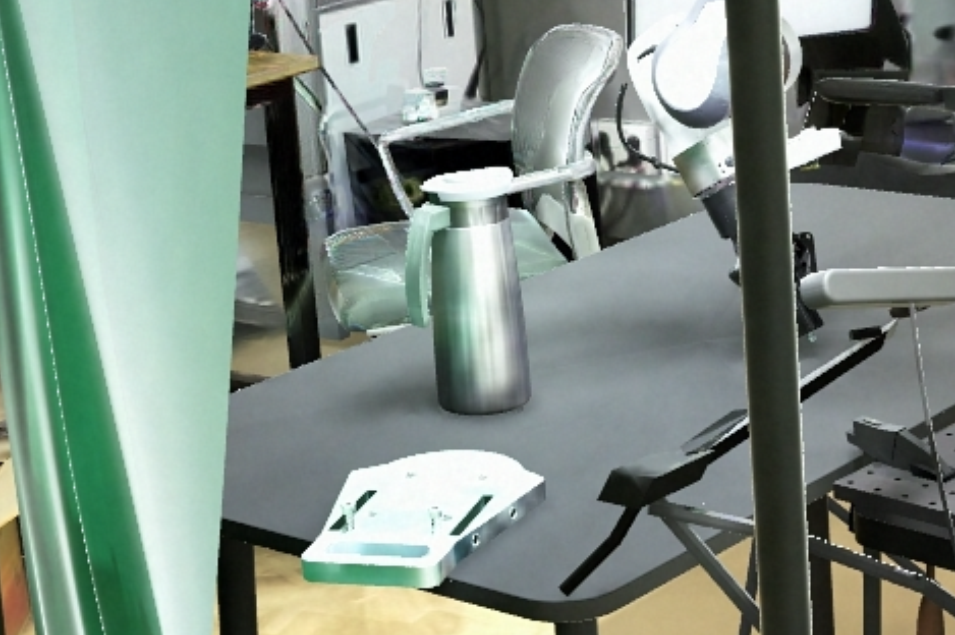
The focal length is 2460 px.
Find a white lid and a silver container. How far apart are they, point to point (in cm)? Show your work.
White lid: at (461, 192), depth ≈ 240.9 cm
Silver container: at (483, 312), depth ≈ 244.3 cm
Gap across the image ≈ 11.9 cm
Depth gap = 244.3 - 240.9 = 3.4 cm
Distance = sqrt(gap across the image^2 + depth gap^2) = sqrt(11.9^2 + 3.4^2) = 12.4 cm
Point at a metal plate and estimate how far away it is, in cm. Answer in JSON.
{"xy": [410, 558], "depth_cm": 206.7}
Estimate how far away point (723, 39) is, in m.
2.397
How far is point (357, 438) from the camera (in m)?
2.442
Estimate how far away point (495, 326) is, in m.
2.449
